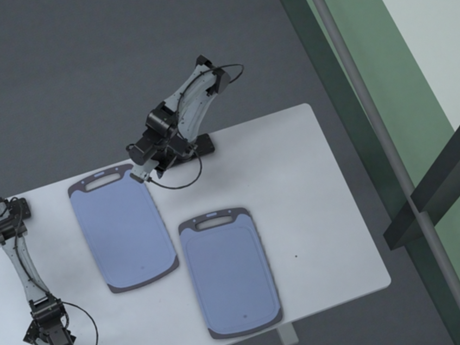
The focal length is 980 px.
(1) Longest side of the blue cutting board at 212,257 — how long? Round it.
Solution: 0.4 m
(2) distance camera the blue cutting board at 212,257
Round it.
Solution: 3.0 m
